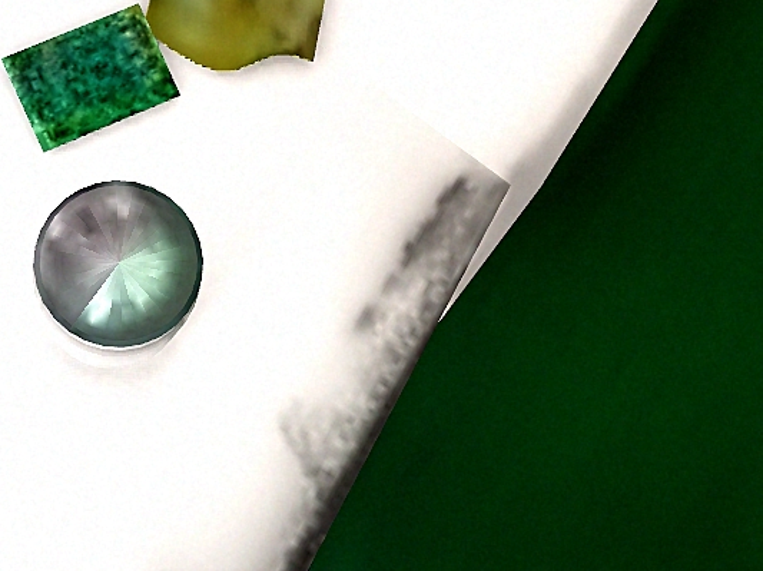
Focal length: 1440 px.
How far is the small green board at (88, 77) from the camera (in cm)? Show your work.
True size: about 5.9 cm
Endpoints: (22, 105), (159, 48)
Apparent size = sqrt((159 - 22)^2 + (105 - 48)^2) = 148 px
Distance from the camera = focal length * true size / apparent size = 1440 * 5.9 / 148 = 57.4 cm
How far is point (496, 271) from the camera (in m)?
0.599
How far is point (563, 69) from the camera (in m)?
0.604
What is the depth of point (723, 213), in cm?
61.7
